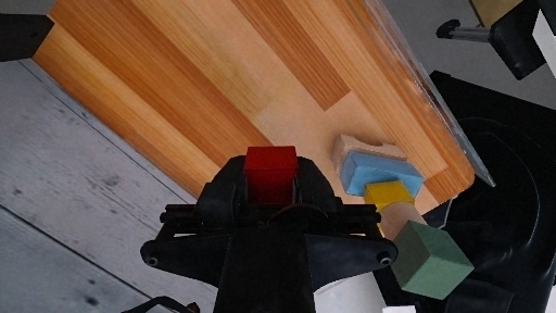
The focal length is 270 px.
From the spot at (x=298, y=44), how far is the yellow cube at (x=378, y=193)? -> 5.6 in.
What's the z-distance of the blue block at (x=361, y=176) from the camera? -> 8.8 in.
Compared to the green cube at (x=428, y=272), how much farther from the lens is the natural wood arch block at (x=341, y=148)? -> 4.0 in.
